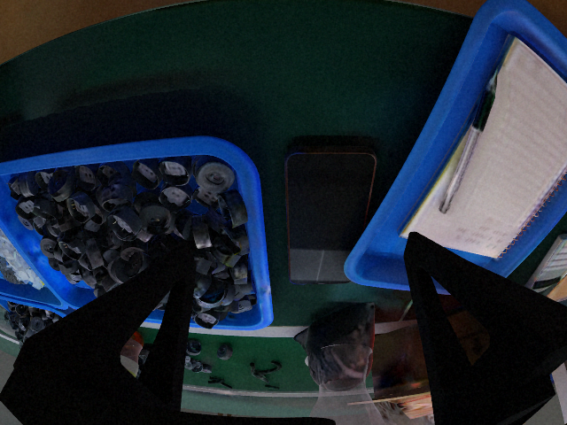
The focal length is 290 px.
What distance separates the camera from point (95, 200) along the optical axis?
0.223 m

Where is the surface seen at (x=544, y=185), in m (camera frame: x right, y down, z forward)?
(0.261, -0.027, 0.212)

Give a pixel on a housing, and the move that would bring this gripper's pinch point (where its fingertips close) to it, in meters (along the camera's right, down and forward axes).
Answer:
(46,208), offset (-0.239, -0.019, 0.106)

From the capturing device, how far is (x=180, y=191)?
231mm

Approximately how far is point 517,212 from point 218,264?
0.302m

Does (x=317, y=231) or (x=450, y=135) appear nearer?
(x=450, y=135)

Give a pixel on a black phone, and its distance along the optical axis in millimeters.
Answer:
(346,174), 218 millimeters

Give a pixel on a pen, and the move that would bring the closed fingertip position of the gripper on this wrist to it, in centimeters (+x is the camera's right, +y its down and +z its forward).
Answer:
(468, 150), offset (13.2, -6.2, 7.1)

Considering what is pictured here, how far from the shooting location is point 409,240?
4.36 inches

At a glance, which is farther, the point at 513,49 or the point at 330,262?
the point at 330,262

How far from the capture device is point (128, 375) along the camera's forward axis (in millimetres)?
62

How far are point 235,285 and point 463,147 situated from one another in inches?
9.69

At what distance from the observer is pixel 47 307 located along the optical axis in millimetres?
365

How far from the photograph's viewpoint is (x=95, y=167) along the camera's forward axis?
214mm

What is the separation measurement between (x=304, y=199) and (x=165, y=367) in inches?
6.70

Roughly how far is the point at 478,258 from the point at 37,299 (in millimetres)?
669

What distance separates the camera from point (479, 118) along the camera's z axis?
0.556 feet

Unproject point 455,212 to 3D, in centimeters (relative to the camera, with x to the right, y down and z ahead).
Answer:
(15.8, 0.0, 23.8)

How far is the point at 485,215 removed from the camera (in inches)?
9.46

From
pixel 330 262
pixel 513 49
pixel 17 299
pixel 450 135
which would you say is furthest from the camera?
pixel 17 299
